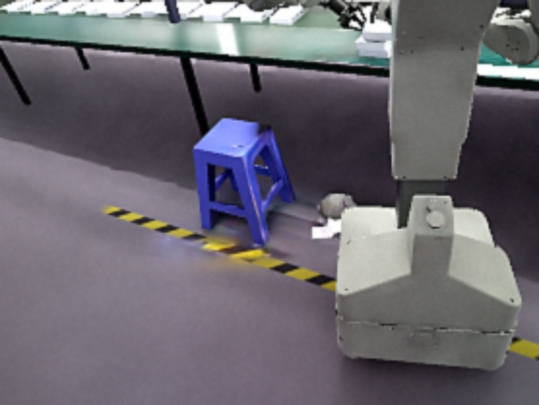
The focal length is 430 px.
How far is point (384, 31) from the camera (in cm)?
150.1
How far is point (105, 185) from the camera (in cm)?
243.6
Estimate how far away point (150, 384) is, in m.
1.473
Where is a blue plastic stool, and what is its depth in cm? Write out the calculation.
Pixel: (243, 140)
Opposite edges: (238, 120), (251, 232)
Apparent size = sqrt((251 - 238)^2 + (232 - 120)^2) = 113 px
Actual size: about 49.2 cm
Depth = focal length * actual size / apparent size = 430 * 49.2 / 113 = 187.2 cm
